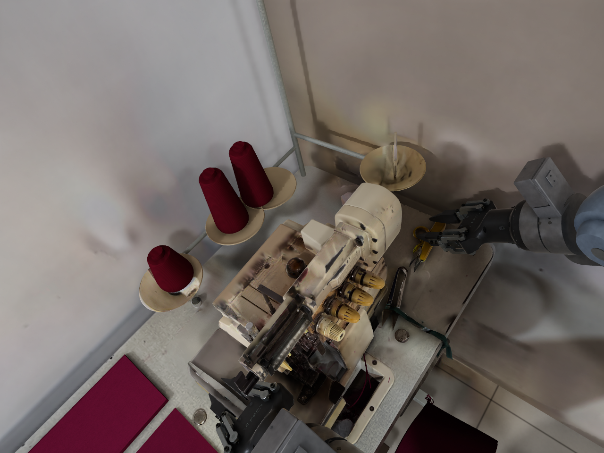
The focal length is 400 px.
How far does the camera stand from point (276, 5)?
68.9 centimetres

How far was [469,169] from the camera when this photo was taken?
2.199ft

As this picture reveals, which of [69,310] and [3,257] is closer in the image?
[3,257]

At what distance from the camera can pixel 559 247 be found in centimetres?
47.4

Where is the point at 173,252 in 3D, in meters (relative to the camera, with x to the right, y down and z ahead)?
(-0.196, 0.039, 0.602)

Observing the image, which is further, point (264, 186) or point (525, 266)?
point (525, 266)

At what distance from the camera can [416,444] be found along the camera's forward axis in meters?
0.655

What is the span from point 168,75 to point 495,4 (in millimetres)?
464

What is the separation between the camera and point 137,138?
0.622 metres

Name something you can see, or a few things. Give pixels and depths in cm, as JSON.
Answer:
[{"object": "tension knob", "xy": [325, 328], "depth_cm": 47.0}, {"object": "red thread cone", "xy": [256, 178], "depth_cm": 66.5}, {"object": "yellow thread snips", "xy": [440, 225], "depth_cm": 71.0}]

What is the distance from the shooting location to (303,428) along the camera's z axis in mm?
301

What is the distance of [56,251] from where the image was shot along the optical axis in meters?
0.595

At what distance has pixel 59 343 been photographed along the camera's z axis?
2.184ft

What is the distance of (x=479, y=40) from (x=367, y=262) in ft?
1.059

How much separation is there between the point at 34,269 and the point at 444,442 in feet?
2.285

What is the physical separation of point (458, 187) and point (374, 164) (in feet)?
0.546

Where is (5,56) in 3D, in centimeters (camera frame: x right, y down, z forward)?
(-34.0, -19.4, 45.3)
